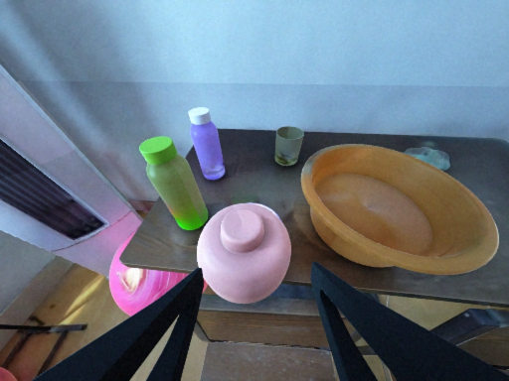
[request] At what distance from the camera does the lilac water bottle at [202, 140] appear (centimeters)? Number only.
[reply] 39.5
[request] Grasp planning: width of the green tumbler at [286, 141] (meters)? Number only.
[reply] 0.078
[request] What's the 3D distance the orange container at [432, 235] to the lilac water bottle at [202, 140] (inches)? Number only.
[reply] 20.2
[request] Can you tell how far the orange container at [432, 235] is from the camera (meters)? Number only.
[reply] 0.307
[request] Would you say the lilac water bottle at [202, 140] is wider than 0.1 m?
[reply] No
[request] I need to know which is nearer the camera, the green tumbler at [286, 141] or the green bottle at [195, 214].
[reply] green bottle
